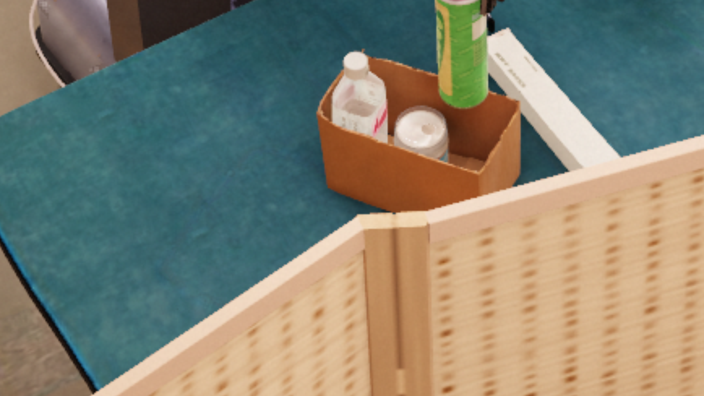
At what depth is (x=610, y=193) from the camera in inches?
122.26

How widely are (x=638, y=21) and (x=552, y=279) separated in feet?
4.56

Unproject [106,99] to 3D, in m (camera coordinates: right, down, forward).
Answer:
(-0.332, -0.133, 4.465)

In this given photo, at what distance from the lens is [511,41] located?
4448 mm

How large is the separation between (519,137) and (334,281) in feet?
4.11

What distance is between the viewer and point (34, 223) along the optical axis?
4336 mm

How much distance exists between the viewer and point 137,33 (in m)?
4.74

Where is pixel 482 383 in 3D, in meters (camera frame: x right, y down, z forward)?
(0.130, 0.184, 3.278)

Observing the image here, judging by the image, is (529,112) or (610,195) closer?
(610,195)

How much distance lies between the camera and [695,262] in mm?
3234

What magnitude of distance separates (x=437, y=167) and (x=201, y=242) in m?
0.34

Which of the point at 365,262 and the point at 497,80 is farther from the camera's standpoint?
the point at 497,80

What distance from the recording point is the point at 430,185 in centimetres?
423.6

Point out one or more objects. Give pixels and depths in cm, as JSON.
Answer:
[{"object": "green snack can", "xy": [458, 34], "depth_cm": 408.6}]

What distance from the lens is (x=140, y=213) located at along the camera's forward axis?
14.240 ft

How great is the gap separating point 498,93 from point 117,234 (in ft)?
1.81

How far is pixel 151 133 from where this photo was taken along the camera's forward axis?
442.5 centimetres

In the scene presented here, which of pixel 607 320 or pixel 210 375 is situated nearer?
pixel 210 375
